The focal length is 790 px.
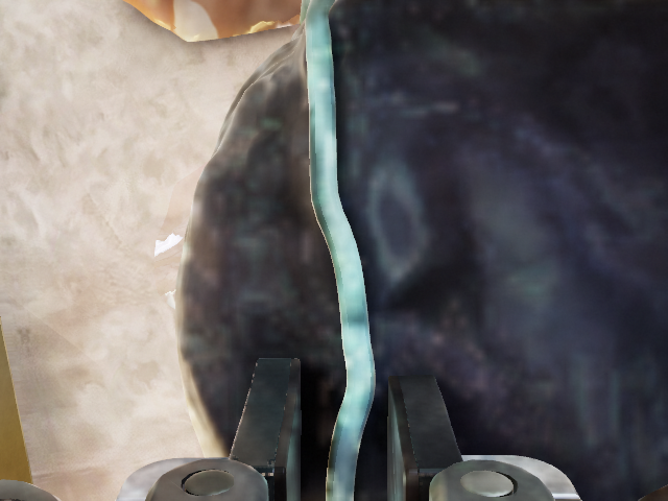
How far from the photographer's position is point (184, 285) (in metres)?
0.150

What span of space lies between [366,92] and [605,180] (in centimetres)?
3.6

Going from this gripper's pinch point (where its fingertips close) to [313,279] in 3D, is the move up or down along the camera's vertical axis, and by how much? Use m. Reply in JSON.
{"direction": "up", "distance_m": 0.023}

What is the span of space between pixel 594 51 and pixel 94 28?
28.1 cm

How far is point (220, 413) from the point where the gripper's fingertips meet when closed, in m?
0.021

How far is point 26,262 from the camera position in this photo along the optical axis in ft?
1.234

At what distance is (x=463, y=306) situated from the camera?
117 mm

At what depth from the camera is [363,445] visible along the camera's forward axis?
112 millimetres

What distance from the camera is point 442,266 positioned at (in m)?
0.117

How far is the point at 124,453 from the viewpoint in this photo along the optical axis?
39.5cm

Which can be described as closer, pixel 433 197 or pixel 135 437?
pixel 433 197

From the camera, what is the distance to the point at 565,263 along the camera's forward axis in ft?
0.372

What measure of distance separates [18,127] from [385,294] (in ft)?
0.972

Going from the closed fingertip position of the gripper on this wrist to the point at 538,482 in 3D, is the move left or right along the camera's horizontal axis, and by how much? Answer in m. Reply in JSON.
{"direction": "right", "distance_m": 0.019}

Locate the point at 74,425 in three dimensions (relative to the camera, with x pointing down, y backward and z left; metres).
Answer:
(0.087, -0.393, 0.129)

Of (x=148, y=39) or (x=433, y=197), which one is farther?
(x=148, y=39)

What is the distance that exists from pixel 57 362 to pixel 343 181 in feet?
1.016

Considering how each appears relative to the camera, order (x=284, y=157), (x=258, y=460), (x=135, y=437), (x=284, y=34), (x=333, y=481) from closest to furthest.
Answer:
(x=258, y=460) < (x=333, y=481) < (x=284, y=157) < (x=284, y=34) < (x=135, y=437)

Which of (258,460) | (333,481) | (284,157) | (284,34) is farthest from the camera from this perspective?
(284,34)

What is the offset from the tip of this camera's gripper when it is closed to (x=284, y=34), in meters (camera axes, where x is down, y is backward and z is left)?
(-0.123, -0.226, 0.024)

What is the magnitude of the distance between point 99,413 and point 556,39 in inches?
12.91

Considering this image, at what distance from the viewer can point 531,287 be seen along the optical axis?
11.5 centimetres

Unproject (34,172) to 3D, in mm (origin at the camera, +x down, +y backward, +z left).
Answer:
(-36, -367, 139)

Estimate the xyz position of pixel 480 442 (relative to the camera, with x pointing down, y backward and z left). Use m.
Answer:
(0.027, -0.111, -0.021)

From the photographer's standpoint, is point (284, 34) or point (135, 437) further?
point (135, 437)

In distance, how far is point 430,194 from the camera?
11.7cm

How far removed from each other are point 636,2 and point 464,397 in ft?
0.230
